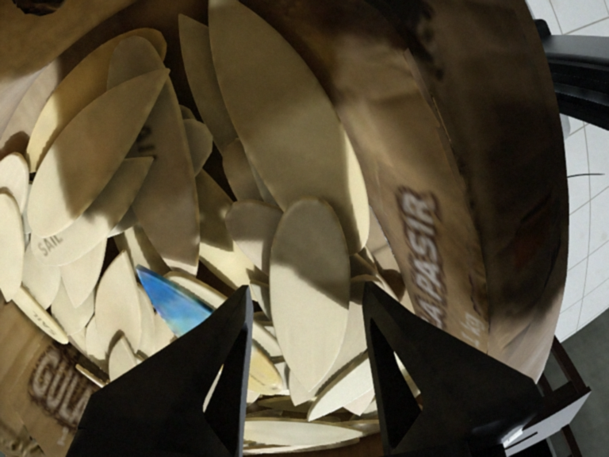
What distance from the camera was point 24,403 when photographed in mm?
118

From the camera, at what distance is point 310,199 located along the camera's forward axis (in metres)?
0.097

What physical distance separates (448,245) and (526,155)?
0.133ft

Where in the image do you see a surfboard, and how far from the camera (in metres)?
(307, 280), 0.111 metres

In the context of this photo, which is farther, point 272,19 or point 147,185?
point 147,185

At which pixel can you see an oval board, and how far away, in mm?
[340, 389], 147 mm

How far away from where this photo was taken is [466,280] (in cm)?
9.4

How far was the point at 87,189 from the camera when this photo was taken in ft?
0.309

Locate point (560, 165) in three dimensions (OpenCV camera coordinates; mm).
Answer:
(97, -24, 82)

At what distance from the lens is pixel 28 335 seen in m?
0.150

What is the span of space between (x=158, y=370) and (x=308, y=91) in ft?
0.285

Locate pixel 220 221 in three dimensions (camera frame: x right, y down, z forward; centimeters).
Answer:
(-3.6, -0.3, 12.3)

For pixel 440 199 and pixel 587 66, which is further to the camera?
pixel 587 66

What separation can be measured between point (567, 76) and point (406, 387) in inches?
17.82

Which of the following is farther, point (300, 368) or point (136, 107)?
point (300, 368)

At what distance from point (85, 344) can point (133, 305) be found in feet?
0.362

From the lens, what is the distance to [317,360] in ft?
0.427

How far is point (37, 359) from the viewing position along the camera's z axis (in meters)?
0.149

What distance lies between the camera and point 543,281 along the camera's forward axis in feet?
0.331
